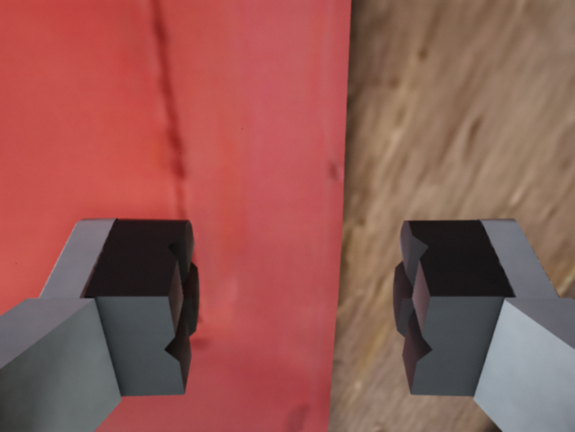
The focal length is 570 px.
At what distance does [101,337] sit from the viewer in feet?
0.22

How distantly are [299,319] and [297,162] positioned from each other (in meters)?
0.04

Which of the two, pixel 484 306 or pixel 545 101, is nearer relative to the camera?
pixel 484 306

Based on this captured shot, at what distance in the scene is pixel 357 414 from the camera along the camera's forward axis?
14.4 centimetres

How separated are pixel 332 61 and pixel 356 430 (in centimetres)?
10.3

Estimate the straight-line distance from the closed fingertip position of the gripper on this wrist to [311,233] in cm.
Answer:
1.7

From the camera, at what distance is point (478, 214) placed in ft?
0.35

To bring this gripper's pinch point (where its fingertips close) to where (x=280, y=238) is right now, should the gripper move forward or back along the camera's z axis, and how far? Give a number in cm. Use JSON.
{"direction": "forward", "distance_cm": 1.8}

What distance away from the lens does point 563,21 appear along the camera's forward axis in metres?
0.09

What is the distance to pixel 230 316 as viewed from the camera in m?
0.12

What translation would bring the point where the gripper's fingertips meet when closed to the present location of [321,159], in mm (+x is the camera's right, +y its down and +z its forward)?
(4, -14, 8)

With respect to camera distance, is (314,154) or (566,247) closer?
(314,154)

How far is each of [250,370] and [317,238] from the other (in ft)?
0.13

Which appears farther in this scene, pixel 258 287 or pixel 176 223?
pixel 258 287

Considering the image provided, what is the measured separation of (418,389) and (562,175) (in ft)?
0.17

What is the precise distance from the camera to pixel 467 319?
0.07 metres

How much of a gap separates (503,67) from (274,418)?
0.09 meters

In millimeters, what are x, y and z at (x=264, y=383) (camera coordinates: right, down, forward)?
(-5, 38, 128)

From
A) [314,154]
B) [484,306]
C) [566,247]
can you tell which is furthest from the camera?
[566,247]

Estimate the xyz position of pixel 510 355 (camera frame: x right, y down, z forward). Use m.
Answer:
(0.025, 0.016, 0.065)

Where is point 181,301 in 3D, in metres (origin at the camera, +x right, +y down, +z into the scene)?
(-0.013, 0.011, 0.072)

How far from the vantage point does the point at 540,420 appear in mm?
64

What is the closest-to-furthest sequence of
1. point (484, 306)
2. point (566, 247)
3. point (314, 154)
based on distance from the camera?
point (484, 306)
point (314, 154)
point (566, 247)

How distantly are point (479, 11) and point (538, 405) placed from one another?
57 mm

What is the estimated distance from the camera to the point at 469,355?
0.07 m

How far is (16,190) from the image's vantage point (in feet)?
0.30

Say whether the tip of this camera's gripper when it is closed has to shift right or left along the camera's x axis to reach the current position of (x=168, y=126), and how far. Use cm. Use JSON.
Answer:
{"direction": "left", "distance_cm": 2.0}
